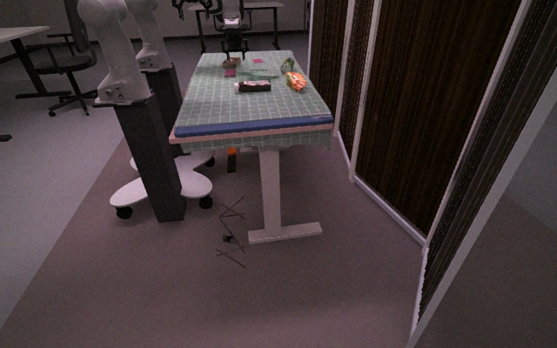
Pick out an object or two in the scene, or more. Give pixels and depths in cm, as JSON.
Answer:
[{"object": "light green dustpan", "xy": [255, 72], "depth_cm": 147.5}, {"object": "dark brown bottle", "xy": [266, 85], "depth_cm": 122.8}]

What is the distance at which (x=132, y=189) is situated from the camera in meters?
1.611

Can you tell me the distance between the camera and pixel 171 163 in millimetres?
1453

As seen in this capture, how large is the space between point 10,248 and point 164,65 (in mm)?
1263

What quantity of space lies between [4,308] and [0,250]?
1.381ft

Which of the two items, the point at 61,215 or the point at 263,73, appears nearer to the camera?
the point at 263,73

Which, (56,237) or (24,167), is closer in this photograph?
(56,237)

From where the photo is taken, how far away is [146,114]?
1.203 m

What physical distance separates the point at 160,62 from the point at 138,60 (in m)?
0.117

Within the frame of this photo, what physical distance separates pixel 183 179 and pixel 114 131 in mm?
1338

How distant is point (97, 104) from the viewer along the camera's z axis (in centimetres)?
114.0

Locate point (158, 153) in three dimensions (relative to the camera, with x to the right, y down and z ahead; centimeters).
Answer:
(-57.1, -9.8, 131.8)

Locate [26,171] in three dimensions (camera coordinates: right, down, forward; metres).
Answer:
(-1.854, -0.016, 2.032)

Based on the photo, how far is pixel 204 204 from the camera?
64.03 inches

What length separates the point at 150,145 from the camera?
1.290m

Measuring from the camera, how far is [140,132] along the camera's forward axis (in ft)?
4.092

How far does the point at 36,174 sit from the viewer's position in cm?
200.1

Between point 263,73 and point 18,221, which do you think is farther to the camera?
point 18,221
